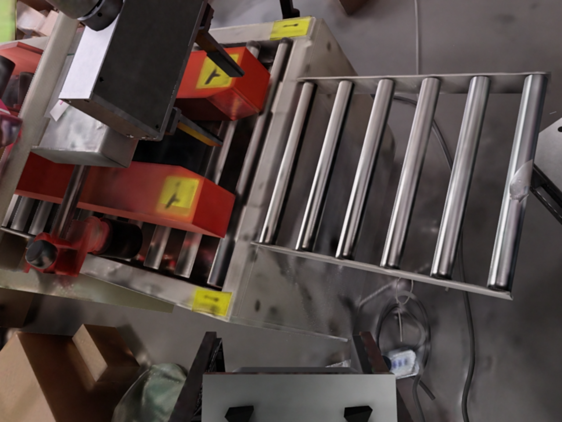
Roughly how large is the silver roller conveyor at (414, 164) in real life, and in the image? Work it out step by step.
Physical size ≈ 35.3 cm
Edge pixels: (288, 141), (529, 185)
Apparent size = √((529 − 288)² + (185 − 141)²) = 245 px
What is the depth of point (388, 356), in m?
1.10
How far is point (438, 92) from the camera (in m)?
0.66
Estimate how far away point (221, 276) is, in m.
0.74
